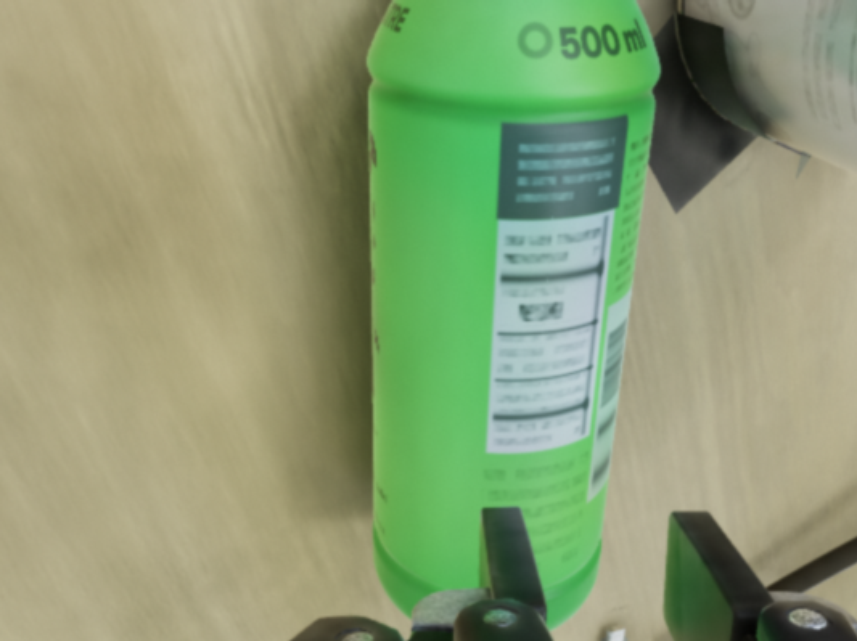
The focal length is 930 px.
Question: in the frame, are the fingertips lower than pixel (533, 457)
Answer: Yes.

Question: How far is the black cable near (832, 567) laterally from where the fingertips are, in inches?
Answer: Approximately 4.8 inches right.

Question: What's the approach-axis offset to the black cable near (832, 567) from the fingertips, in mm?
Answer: The black cable near (832, 567) is 167 millimetres ahead.

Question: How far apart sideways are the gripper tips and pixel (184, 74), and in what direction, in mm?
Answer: Close to 89 millimetres left.

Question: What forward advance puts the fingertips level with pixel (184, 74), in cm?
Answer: About 7.8 centimetres along the axis.

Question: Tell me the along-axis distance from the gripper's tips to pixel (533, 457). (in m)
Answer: About 0.055 metres.

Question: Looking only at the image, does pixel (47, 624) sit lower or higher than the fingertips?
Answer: In the image, pixel (47, 624) appears lower than the fingertips.

